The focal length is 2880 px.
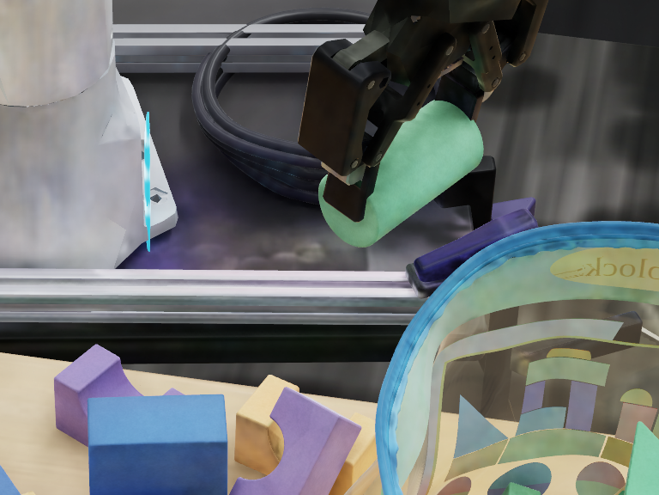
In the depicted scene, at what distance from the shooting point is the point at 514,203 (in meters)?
1.934

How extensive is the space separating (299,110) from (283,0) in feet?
0.408

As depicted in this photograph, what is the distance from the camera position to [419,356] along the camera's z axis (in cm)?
129.5

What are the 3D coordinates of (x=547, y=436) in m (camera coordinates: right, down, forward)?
(0.109, 0.095, 1.445)

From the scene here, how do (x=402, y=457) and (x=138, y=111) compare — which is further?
(x=138, y=111)

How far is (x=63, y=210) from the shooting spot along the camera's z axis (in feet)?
5.842

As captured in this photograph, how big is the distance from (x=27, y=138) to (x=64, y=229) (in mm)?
75

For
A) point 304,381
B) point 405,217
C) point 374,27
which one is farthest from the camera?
point 304,381

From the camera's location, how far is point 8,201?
69.72 inches

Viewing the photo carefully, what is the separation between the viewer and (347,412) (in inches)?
65.66

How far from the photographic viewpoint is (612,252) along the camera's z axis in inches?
53.63

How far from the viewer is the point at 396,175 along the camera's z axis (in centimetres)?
128.7

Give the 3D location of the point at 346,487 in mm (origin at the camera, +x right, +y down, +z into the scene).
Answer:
(9, 133, 1598)

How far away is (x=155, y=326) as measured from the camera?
1806mm

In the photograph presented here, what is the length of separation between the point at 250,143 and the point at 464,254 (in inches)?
7.46

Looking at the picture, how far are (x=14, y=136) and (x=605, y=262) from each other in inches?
19.64

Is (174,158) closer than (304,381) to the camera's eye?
Yes
